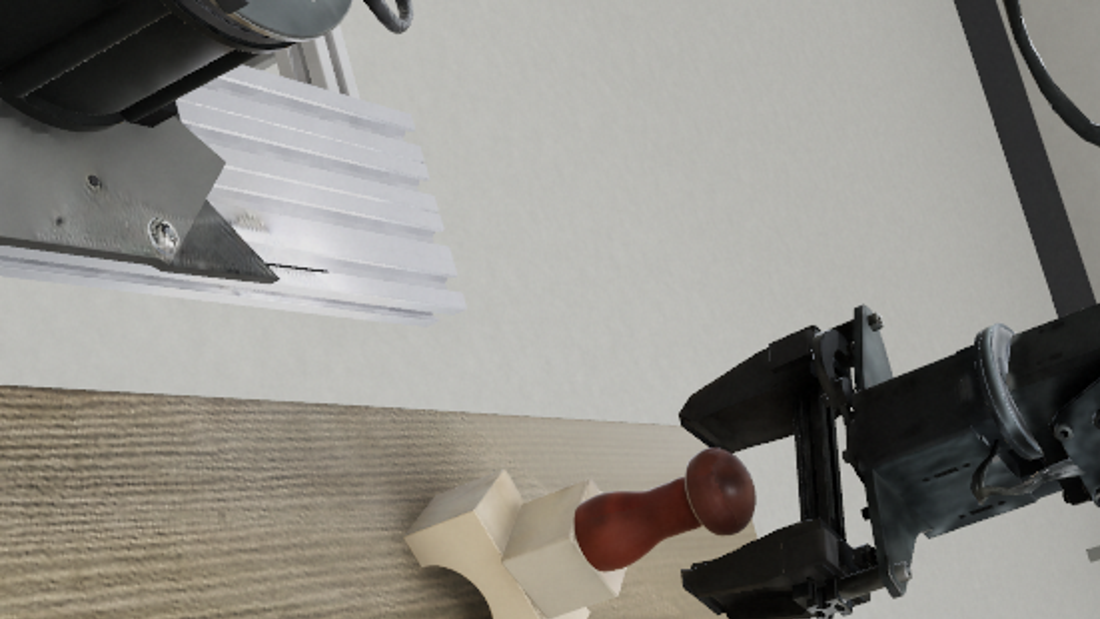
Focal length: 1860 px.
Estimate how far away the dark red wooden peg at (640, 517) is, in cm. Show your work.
Physical size: about 5.9 cm
Edge pixels: (576, 539), (752, 480)
Size in the image = sqrt((752 - 576)^2 + (539 - 480)^2) = 186 px
Depth = focal length * physical size / size in the image = 1860 * 5.9 / 186 = 59.0 cm
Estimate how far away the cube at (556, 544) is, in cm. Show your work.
Physical size: about 4.0 cm
Edge pixels: (540, 497), (578, 608)
Size in the image = sqrt((578 - 540)^2 + (608 - 497)^2) = 117 px
Depth = focal length * physical size / size in the image = 1860 * 4.0 / 117 = 63.6 cm
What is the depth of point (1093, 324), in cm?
51.3
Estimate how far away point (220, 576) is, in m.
0.525
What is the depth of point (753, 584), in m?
0.536
